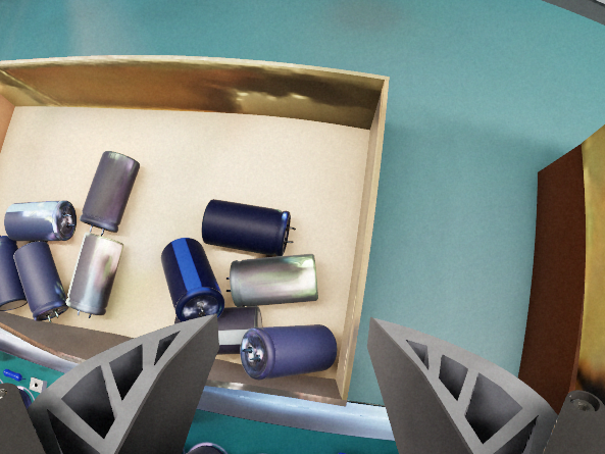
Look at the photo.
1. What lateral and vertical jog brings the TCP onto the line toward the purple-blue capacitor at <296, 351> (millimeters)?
3 mm to the right and 84 mm down
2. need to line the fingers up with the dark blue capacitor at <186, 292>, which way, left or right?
left
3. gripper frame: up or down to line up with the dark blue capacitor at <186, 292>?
down
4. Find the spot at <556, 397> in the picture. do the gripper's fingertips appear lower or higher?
higher
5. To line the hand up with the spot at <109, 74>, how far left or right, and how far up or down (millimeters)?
146 mm to the left and 104 mm up
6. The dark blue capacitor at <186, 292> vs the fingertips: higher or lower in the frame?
higher
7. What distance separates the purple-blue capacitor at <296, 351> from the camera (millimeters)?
~275 mm
